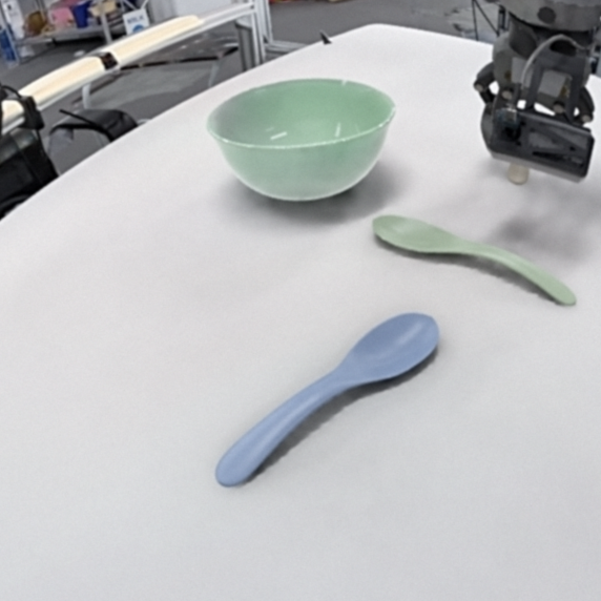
less depth (the blue spoon at (393, 352) vs the point at (367, 220)) = blue spoon at (393, 352)
more remote of the light green spoon at (439, 239) and the point at (511, 142) = light green spoon at (439, 239)
viewer distance to the point at (29, 232) (cm) = 46.1
